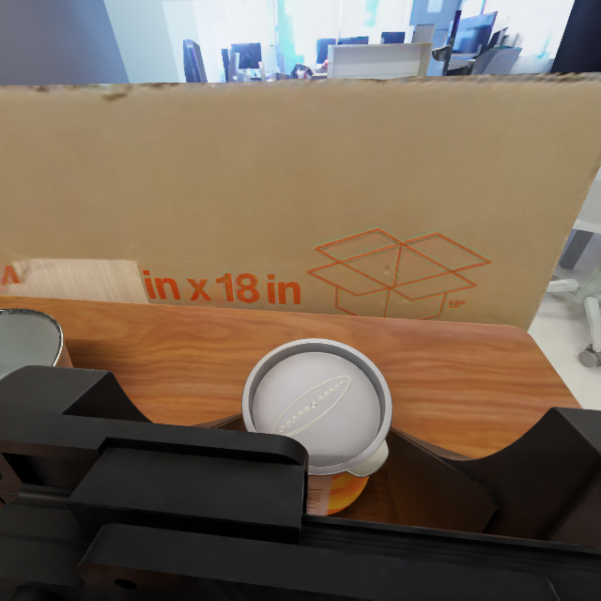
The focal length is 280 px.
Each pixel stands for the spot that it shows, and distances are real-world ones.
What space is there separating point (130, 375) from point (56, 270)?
171mm

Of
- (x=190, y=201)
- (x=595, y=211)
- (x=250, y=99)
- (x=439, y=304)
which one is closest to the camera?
(x=250, y=99)

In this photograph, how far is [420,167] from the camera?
21.9cm

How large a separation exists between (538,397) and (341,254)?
0.571ft

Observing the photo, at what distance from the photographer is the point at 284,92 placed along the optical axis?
0.652 feet

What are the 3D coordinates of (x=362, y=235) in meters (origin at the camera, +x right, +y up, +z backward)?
(0.055, 0.057, -0.247)

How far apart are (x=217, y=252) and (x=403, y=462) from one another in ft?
0.725

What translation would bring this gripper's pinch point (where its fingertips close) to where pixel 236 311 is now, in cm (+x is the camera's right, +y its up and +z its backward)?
(-6.5, 5.9, -9.8)

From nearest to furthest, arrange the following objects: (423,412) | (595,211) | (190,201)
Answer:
(423,412) → (190,201) → (595,211)

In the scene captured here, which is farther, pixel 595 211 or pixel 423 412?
pixel 595 211

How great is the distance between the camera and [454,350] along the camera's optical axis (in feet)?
0.705

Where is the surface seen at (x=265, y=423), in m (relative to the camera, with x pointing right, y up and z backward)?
(-0.015, -0.053, -0.122)

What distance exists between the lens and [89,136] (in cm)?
22.6

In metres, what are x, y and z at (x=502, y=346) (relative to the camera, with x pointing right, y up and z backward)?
(0.156, -0.035, -0.218)

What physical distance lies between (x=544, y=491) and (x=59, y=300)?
1.152ft

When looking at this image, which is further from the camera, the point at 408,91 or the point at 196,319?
the point at 196,319

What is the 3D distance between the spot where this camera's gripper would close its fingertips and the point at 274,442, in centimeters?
12.5

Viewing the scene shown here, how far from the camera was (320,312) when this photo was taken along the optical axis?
285 mm

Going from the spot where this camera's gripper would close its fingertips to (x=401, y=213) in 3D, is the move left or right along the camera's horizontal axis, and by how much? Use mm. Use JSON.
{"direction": "right", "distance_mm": 77}

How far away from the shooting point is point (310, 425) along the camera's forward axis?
0.121 meters

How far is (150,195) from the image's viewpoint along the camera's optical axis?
244 millimetres

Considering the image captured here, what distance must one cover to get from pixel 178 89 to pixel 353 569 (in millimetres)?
270

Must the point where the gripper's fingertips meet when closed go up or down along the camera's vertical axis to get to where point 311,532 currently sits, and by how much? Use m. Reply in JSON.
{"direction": "up", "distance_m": 0.037}

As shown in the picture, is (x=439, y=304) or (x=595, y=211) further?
(x=595, y=211)

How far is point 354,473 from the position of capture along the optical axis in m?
0.100

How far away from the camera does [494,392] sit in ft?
0.615

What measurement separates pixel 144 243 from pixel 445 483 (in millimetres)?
284
